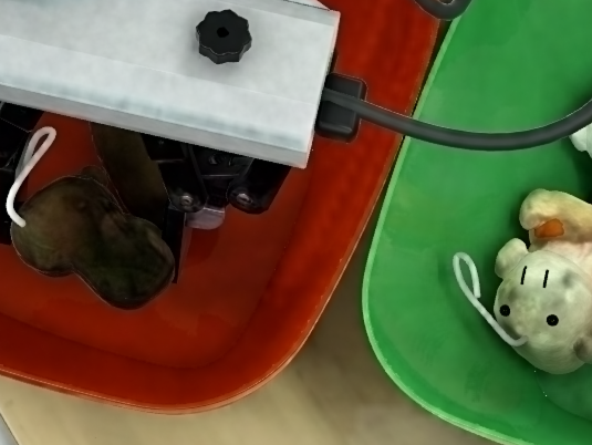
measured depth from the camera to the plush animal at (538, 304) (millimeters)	868
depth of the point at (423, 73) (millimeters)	873
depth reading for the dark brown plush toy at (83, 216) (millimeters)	880
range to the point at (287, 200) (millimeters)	950
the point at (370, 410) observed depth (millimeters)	914
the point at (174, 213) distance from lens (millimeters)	874
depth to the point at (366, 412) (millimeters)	914
